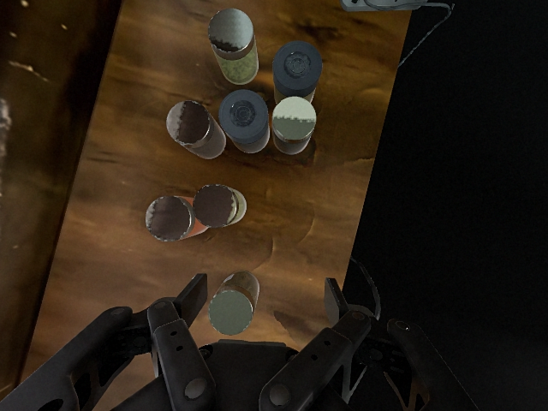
[request] Which of these is closer to the viewer: the spot at pixel (420, 155) or the spot at pixel (235, 324)?
[reply] The spot at pixel (235, 324)
[request] How far off is the spot at pixel (399, 157) from whoever took this picture?
[reply] 107.6 centimeters
[request] Compute the norm of the vector from the spot at pixel (547, 268) to the spot at pixel (399, 157).
[reply] 90.3 centimeters
[request] Could you estimate how much farther the spot at pixel (530, 0) is from the camera than the spot at pixel (239, 128)?
[reply] 71.8 centimeters
[request] How far off is the spot at pixel (530, 0) from the spot at pixel (235, 324)?
[reply] 200.5 centimeters
[request] Looking at this photo, what's the depth of the spot at pixel (485, 254)?
[reply] 102.6 centimeters
